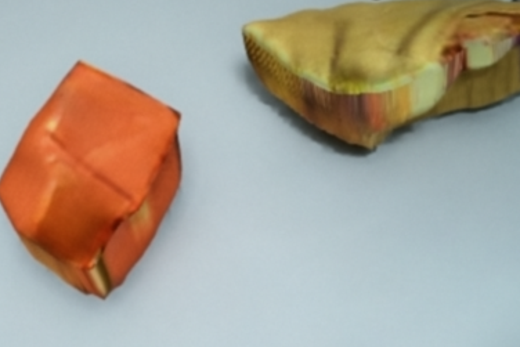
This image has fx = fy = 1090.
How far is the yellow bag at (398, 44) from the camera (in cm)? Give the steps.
True size ≈ 5.8 cm
Edge pixels: (392, 0), (410, 124)
Size in the image = √((410 - 392)² + (124 - 0)²) = 125 px
Distance = focal length · true size / size in the image = 1090 · 5.8 / 125 = 50.6 cm
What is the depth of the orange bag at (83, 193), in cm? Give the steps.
True size ≈ 9.2 cm
Edge pixels: (43, 265), (142, 91)
Size in the image = √((142 - 43)² + (265 - 91)²) = 200 px
Distance = focal length · true size / size in the image = 1090 · 9.2 / 200 = 50.1 cm
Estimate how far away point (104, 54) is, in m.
0.577
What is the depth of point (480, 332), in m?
0.469
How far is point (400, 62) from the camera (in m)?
0.454
